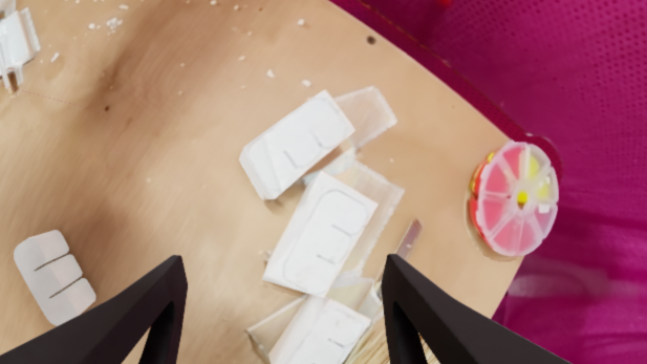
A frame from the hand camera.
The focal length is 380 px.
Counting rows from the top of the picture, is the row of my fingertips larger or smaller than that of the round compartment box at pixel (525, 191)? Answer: Larger
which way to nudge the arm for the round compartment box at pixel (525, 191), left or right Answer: Right
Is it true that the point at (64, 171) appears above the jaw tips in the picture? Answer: Yes
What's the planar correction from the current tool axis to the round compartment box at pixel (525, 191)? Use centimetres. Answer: 22.1 cm right, 8.5 cm down
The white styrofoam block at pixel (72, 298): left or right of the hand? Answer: Left
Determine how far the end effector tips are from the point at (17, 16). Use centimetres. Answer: About 33.4 cm
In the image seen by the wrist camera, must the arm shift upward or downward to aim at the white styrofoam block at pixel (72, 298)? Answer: Down
